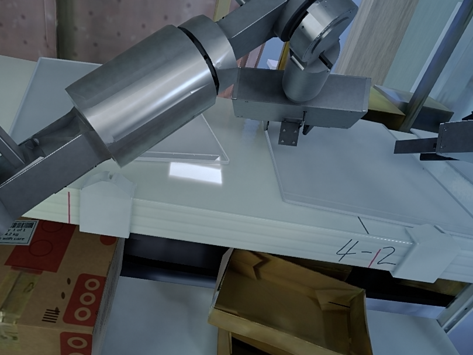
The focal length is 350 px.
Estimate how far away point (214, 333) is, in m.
0.960
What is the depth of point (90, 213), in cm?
40.4
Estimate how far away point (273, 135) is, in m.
0.625
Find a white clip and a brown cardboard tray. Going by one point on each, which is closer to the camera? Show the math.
White clip: at (430, 238), depth ≈ 42.5 cm
Brown cardboard tray: at (273, 303), depth ≈ 92.2 cm
Depths: 42.5 < 92.2
Closer to the camera: white clip
